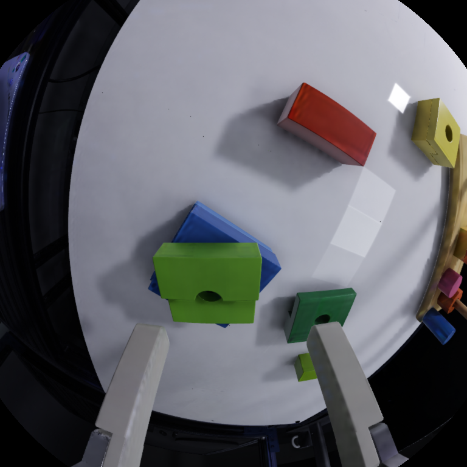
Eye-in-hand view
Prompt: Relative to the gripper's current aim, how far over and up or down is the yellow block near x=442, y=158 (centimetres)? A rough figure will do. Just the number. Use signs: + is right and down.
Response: [20, -12]

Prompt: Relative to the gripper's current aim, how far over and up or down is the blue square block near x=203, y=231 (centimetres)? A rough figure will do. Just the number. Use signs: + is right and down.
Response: [-2, -4]

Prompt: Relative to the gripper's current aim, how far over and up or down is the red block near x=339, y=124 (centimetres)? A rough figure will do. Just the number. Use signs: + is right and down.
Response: [6, -11]

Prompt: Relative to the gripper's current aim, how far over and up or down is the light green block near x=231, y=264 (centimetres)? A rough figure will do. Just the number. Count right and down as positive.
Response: [0, -3]

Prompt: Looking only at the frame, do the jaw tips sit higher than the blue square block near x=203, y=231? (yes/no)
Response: No.

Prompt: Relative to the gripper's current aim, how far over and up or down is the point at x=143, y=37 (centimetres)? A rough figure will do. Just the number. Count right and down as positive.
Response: [-8, -20]

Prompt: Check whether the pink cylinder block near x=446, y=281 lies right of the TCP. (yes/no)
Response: Yes.

